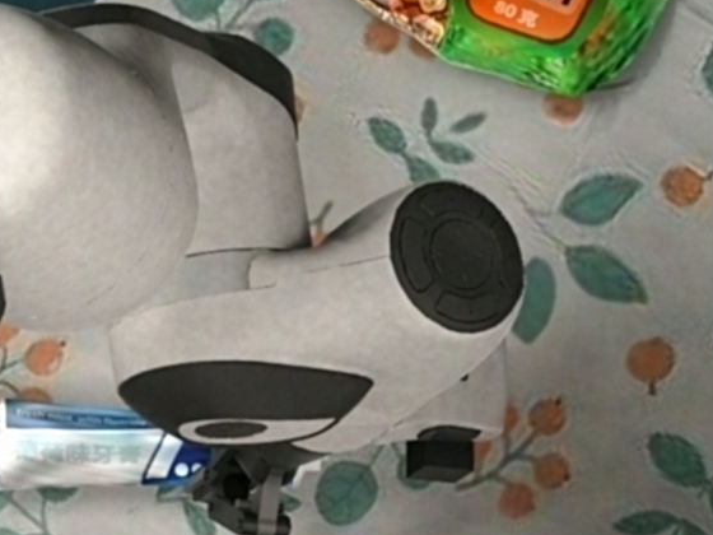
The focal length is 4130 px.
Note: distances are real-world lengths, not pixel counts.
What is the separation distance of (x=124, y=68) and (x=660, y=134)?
0.680 metres

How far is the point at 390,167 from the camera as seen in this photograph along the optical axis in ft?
7.140

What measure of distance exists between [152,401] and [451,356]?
5.18 inches

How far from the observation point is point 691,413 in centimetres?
213.8

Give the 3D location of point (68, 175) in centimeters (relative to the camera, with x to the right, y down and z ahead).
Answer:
(-10.4, -3.3, 148.4)

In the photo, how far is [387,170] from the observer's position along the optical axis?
2.176m

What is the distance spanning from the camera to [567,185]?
2.175 meters

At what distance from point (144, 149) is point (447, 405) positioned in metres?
0.424

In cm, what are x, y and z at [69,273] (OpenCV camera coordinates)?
(-10.6, 0.2, 152.8)

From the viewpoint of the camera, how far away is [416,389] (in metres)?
1.832

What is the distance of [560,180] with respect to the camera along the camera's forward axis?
7.138 feet

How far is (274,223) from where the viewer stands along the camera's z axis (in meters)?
1.797

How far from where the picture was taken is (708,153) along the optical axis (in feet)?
7.160

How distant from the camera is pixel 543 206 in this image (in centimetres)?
217.1

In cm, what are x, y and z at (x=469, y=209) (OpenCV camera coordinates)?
(4.9, -2.5, 179.7)
